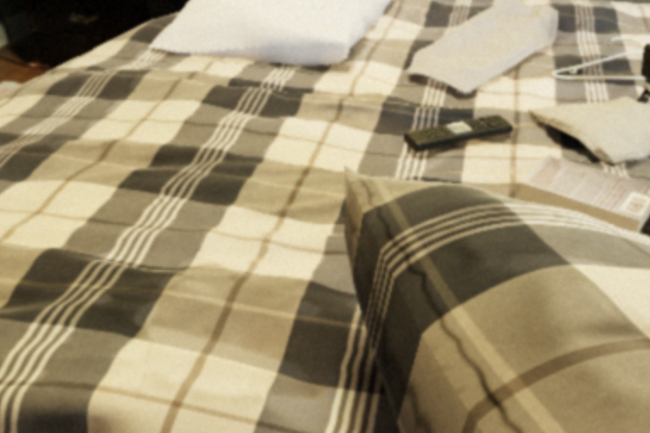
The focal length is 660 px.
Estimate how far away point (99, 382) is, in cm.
58.1
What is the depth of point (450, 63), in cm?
134.1
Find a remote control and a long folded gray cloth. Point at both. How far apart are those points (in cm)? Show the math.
Remote control: at (435, 138), depth ≈ 107.0 cm
Long folded gray cloth: at (481, 55), depth ≈ 141.2 cm
Offset across the image ≈ 25.5 cm
Depth offset = 141.2 - 107.0 = 34.2 cm
Distance = √(offset across the image² + depth offset²) = √(25.5² + 34.2²) = 42.7 cm
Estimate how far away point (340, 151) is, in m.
1.07
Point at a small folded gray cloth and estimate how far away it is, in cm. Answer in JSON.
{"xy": [635, 140], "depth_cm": 108.2}
